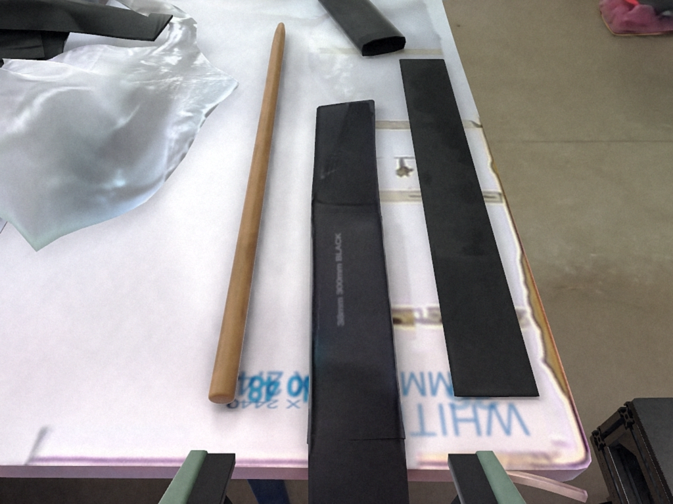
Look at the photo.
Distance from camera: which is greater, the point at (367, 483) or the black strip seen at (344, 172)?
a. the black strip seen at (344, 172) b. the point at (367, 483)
a. the black strip seen at (344, 172)
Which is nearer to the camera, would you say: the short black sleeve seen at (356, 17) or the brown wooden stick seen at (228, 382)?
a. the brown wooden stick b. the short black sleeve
a. the brown wooden stick
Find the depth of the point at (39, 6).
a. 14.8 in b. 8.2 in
a. 14.8 in
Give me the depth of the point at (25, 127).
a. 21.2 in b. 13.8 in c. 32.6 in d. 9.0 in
d. 9.0 in
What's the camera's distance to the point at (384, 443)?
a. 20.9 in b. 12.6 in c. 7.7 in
c. 7.7 in
